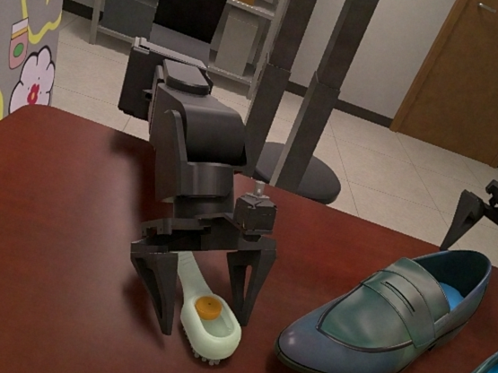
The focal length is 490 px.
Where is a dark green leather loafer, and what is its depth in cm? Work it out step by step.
Position in the image: (432, 288)
Edges: (365, 278), (414, 359)
Size in pixels = √((414 - 365)² + (359 - 278)²) = 95 px
True size ≈ 10.0 cm
Depth = focal length × true size / size in pixels = 490 × 10.0 / 95 = 51.6 cm
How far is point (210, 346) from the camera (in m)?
0.429
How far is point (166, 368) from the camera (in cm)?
43.1
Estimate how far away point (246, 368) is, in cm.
46.5
